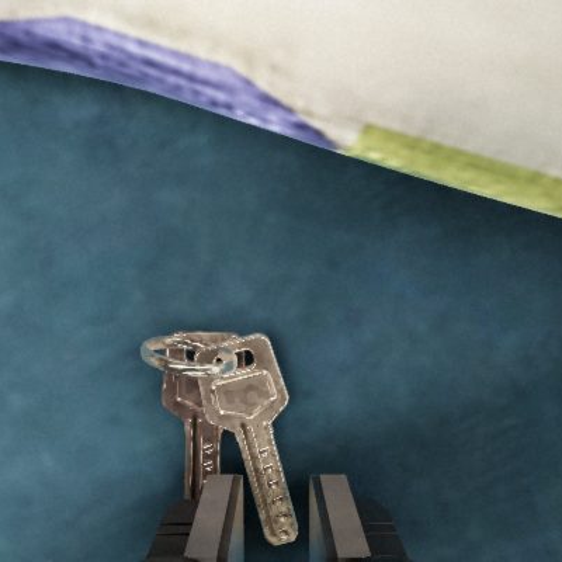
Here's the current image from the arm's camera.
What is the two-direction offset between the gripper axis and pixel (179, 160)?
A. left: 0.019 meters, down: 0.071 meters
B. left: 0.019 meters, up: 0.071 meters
B
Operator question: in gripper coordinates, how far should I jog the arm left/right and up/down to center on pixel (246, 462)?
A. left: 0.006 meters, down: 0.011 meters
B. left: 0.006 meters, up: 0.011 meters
B
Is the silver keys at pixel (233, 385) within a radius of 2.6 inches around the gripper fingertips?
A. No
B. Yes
B
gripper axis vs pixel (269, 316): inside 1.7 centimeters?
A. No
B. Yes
A
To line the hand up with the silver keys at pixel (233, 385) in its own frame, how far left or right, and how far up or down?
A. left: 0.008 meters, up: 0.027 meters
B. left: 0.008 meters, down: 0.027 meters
A
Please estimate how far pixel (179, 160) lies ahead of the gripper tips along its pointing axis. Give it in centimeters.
1.2 centimeters
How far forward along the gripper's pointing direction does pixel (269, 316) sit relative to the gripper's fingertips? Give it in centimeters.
1.3 centimeters
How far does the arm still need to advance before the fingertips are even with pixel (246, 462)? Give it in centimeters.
0.9 centimeters
